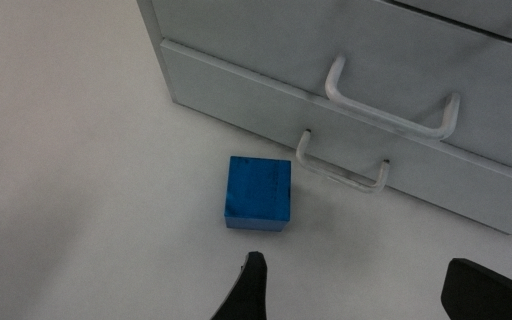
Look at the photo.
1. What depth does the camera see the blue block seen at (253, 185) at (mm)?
About 221 mm from the camera.
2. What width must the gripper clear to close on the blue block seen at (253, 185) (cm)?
Around 4.8 cm, I'd say.
